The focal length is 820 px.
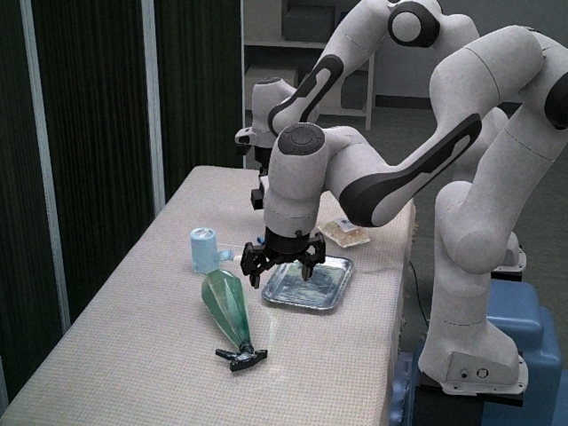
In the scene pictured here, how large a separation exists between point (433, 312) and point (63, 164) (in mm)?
1352

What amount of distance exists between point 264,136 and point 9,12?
740 mm

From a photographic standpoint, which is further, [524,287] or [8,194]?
[8,194]

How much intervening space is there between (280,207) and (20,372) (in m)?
1.359

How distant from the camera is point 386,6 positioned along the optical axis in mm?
1954

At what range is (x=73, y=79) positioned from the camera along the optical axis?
2.475 metres

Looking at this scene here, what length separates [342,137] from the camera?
1265mm

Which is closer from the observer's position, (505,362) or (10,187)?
(505,362)

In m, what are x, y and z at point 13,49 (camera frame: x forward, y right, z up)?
(2.181, -0.719, 0.436)

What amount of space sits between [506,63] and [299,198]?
388 mm

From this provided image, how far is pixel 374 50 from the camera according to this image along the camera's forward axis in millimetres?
2009

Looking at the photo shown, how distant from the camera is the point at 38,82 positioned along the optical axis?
2340mm

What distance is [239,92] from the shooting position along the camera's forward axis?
3291mm

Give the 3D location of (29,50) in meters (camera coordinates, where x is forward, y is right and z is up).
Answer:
(2.275, -0.705, 0.452)

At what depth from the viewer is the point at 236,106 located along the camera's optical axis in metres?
3.300

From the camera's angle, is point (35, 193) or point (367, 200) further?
point (35, 193)

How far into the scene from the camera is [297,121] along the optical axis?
6.702 ft
